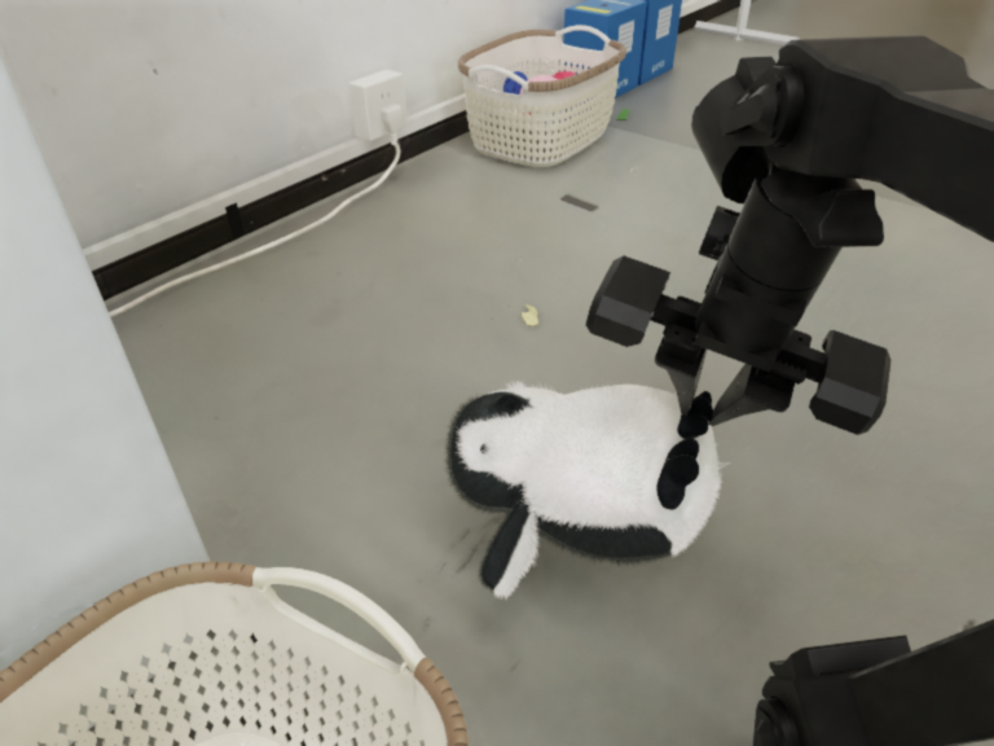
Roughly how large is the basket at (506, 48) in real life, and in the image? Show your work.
Real size ≈ 27.1 cm
Edge pixels: (466, 104), (615, 91)
Size in pixels = √((615 − 466)² + (104 − 91)²) = 150 px
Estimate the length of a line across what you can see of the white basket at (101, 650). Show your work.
Real size ≈ 20.4 cm
Edge pixels: (24, 653), (423, 653)
Size in pixels = 423 − 24 = 399 px
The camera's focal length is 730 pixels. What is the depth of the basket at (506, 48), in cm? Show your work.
Distance from the camera = focal length × real size ÷ size in pixels = 730 × 27.1 ÷ 150 = 131.9 cm
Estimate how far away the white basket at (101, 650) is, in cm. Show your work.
Distance from the camera = focal length × real size ÷ size in pixels = 730 × 20.4 ÷ 399 = 37.3 cm
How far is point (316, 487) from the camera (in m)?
0.69
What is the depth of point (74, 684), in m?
0.40
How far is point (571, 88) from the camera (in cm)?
117.2
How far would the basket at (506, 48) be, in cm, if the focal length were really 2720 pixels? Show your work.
Distance from the camera = focal length × real size ÷ size in pixels = 2720 × 27.1 ÷ 150 = 491.4 cm
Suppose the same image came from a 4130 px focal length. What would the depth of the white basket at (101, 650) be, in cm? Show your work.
Distance from the camera = focal length × real size ÷ size in pixels = 4130 × 20.4 ÷ 399 = 211.2 cm
